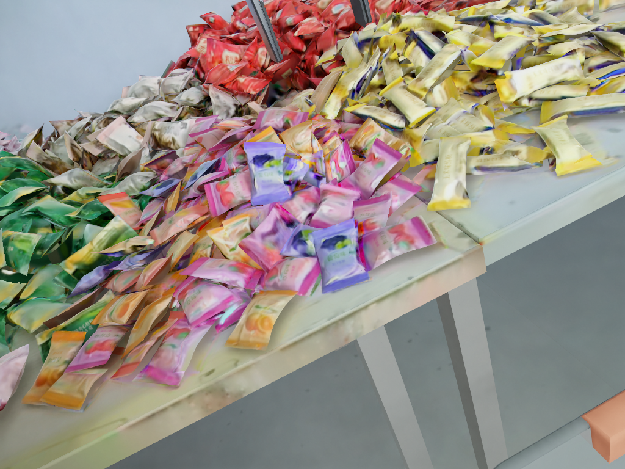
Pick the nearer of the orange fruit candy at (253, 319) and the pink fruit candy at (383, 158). orange fruit candy
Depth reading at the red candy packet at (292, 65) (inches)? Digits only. 25.4
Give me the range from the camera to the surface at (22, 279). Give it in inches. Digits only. 17.5
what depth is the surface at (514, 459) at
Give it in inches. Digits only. 20.3
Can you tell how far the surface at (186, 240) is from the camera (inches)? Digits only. 15.5
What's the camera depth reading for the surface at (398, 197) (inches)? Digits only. 14.9
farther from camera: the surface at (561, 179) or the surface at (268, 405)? surface at (268, 405)
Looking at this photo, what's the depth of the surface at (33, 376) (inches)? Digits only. 14.4
